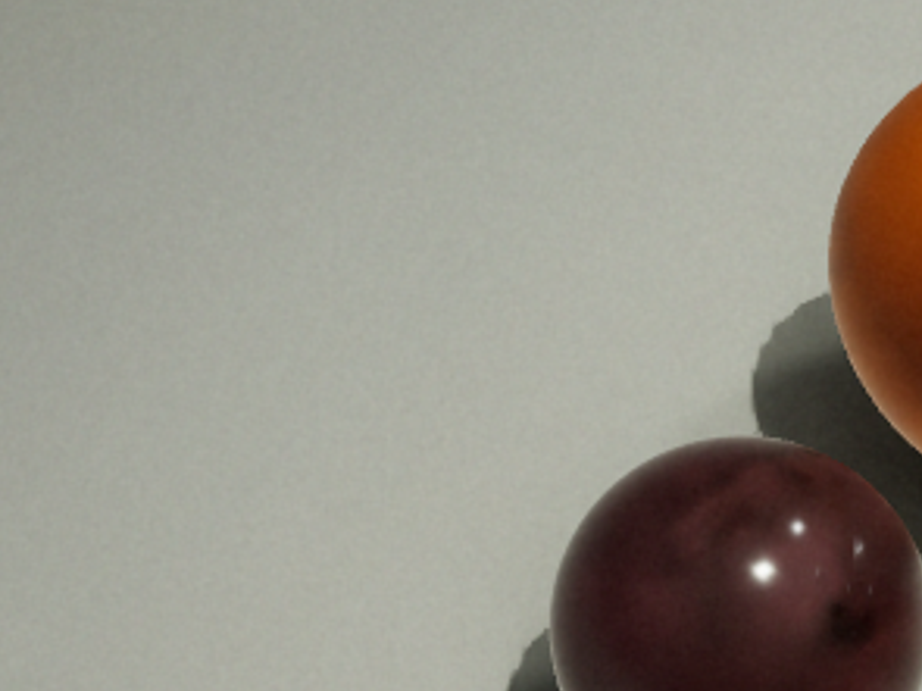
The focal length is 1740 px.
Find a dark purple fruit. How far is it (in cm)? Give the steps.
Location: (717, 670)
Edge pixels: (560, 561), (921, 682)
Size in pixels = √((921 − 560)² + (682 − 561)²) = 381 px
Real size ≈ 5.0 cm
Distance = focal length × real size / size in pixels = 1740 × 5.0 / 381 = 22.8 cm
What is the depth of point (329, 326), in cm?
31.0
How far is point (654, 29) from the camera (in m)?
0.372
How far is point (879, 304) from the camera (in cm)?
25.5
